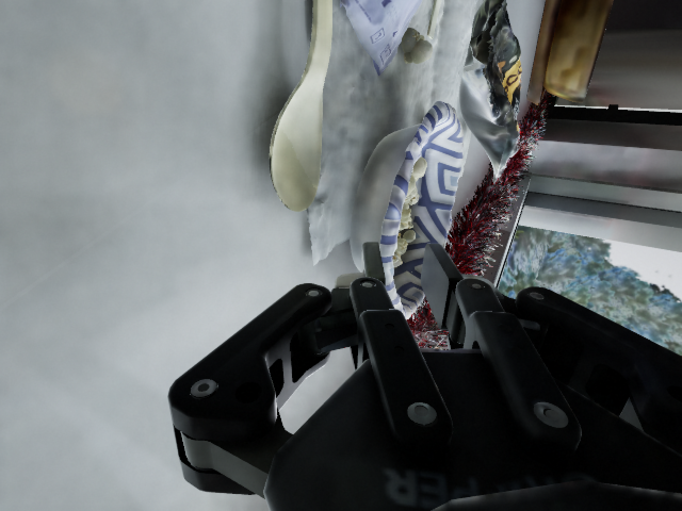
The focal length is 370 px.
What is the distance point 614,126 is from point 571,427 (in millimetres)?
1649

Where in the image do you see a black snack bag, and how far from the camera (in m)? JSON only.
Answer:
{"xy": [500, 135], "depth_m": 0.385}

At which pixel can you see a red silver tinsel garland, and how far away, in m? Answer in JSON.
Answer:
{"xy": [484, 218], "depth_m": 0.541}

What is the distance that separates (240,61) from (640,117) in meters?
1.710

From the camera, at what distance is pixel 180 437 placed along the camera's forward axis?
8.6 centimetres

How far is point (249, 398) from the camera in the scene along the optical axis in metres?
0.084

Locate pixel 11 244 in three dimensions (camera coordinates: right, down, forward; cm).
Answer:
(-7.2, -0.2, 8.1)

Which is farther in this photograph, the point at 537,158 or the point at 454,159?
the point at 537,158

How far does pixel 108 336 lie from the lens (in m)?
0.105

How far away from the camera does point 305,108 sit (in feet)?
0.498

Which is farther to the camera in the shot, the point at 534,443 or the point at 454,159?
the point at 454,159

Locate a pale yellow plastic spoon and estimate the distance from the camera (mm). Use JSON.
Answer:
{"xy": [302, 183], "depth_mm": 160}

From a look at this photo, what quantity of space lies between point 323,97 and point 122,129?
0.324ft

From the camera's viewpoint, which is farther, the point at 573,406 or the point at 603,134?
the point at 603,134

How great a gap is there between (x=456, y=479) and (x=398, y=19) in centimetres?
20.8

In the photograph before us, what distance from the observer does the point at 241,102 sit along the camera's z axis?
0.129 meters

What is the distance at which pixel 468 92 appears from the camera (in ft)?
1.146

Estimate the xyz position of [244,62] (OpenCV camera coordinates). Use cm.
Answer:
(-3.3, -6.7, 12.7)

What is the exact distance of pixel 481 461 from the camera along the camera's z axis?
6.9cm

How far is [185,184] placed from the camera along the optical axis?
117mm
